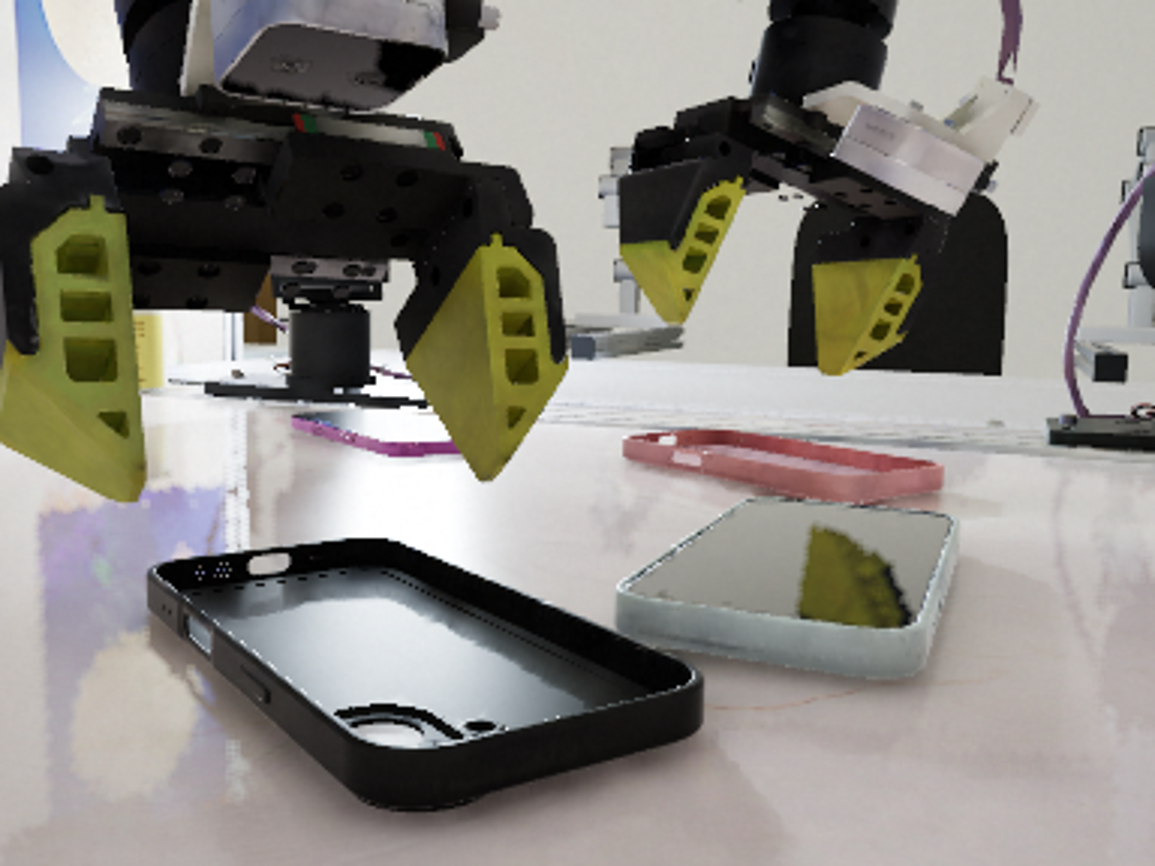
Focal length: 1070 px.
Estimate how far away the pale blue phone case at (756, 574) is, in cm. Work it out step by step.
Actual size ≈ 7.6 cm
Edge pixels: (652, 559), (944, 601)
Apparent size = √((944 - 652)² + (601 - 559)²) = 295 px
Distance from the camera = focal length × actual size / apparent size = 1070 × 7.6 / 295 = 27.6 cm
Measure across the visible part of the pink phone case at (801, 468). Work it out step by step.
Actual size ≈ 15.2 cm
Edge pixels: (622, 440), (934, 490)
Apparent size = √((934 - 622)² + (490 - 440)²) = 316 px
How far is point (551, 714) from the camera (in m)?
0.211
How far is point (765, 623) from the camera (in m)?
0.244
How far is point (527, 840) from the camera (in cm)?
16.6
